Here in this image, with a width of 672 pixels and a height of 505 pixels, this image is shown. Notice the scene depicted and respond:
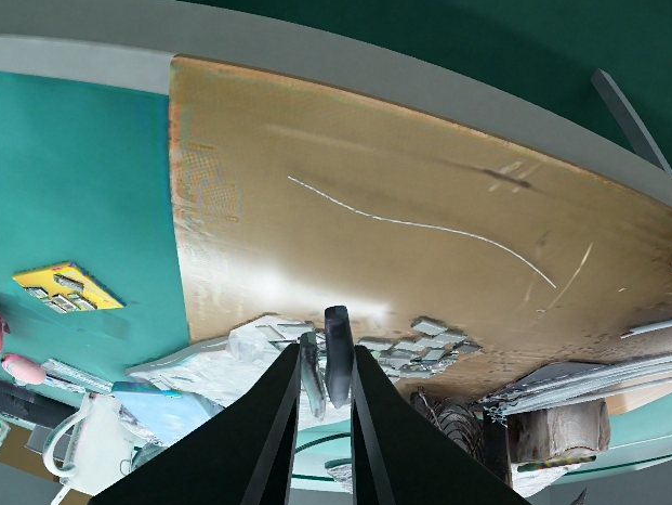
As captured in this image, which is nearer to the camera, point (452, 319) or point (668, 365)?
point (452, 319)

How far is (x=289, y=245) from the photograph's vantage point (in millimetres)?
149

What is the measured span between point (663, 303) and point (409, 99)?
0.184 meters

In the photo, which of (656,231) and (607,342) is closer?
(656,231)

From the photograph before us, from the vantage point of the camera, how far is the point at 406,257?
151 mm

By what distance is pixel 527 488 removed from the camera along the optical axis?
0.623 m

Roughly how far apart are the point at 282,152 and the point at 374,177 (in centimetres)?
2.7

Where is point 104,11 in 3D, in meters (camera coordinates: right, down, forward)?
(-0.065, -0.067, 0.094)

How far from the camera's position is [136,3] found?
0.099 m

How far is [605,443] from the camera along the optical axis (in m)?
0.269

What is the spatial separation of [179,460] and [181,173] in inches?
3.57

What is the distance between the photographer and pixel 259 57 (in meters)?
0.097

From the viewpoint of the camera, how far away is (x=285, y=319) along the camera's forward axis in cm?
19.4

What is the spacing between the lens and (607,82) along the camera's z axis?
30.95 inches

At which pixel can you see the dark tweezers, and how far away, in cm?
(338, 382), 12.1 cm

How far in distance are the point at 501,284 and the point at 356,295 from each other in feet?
0.197

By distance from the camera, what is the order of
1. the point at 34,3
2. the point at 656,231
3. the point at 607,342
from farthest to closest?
the point at 607,342
the point at 656,231
the point at 34,3

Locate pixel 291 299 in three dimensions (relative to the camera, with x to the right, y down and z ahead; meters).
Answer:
(-0.019, 0.020, 0.181)
